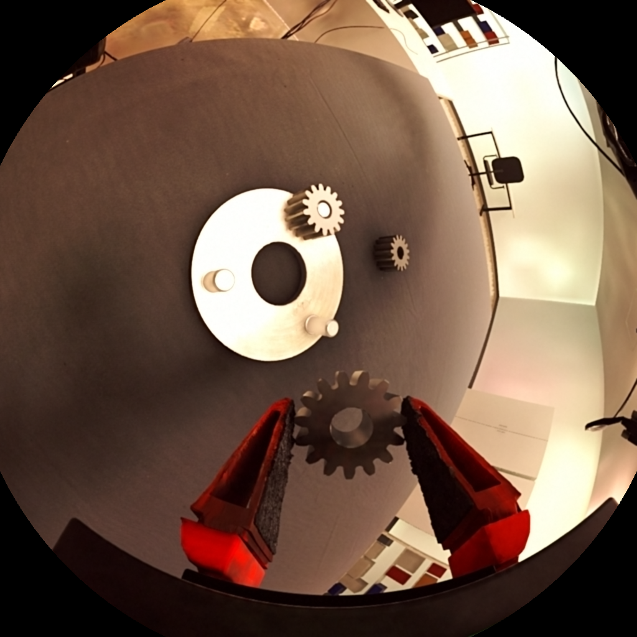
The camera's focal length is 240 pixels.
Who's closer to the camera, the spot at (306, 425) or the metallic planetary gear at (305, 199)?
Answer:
the spot at (306, 425)
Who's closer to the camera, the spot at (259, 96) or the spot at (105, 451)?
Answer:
the spot at (105, 451)
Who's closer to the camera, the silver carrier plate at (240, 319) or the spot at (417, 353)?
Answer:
the silver carrier plate at (240, 319)
